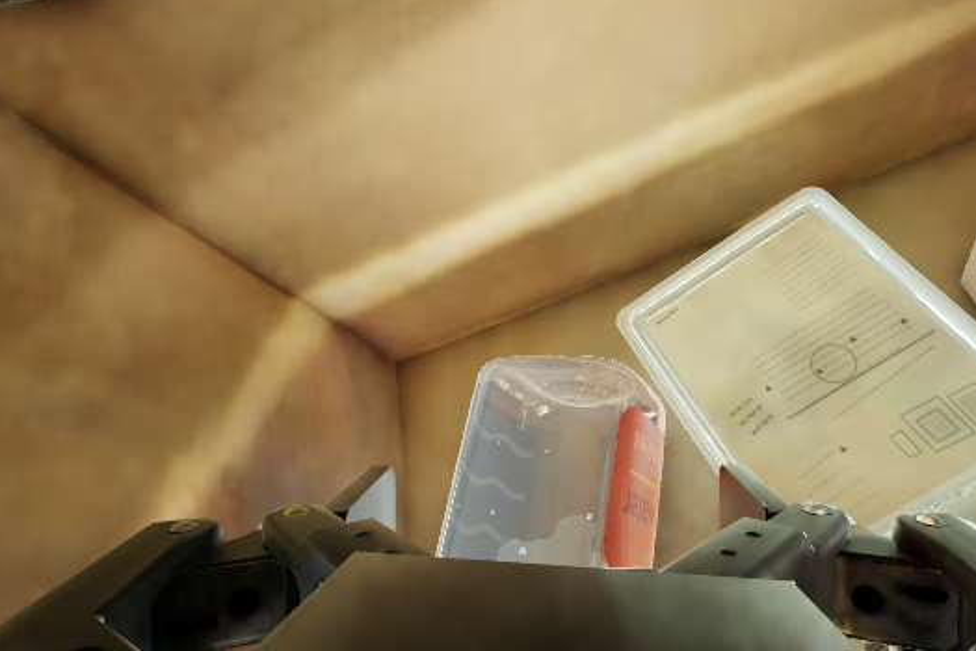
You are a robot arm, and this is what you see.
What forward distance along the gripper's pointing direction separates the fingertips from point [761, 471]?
2.4 cm ahead.
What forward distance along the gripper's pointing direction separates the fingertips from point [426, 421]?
10.8 cm ahead.
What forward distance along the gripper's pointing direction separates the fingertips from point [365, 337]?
10.8 cm ahead.
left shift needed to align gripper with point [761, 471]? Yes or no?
no
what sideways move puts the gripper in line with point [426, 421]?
Something like 6.1 cm left.
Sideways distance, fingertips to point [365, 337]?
9.0 cm left.
